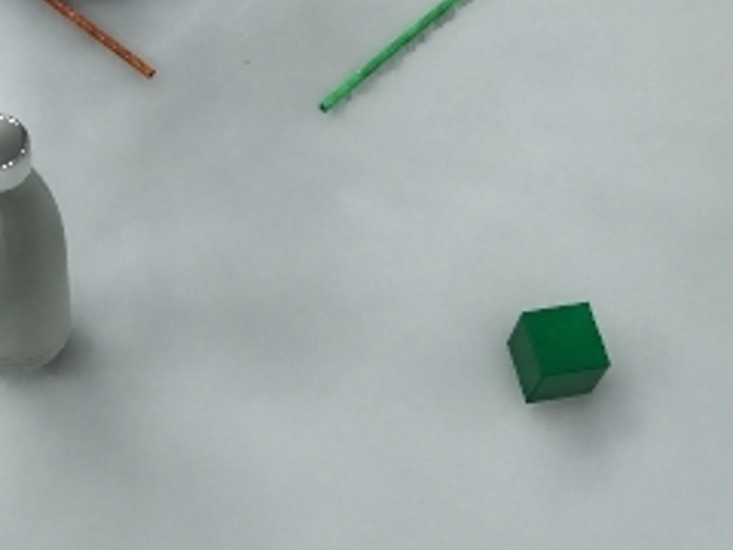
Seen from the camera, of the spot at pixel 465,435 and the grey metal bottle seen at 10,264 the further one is the spot at pixel 465,435.
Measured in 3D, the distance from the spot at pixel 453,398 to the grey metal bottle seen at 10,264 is 33.7 cm.
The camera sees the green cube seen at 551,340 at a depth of 97.0 cm.
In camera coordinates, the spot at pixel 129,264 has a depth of 100.9 cm.
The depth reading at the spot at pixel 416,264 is 104.1 cm.
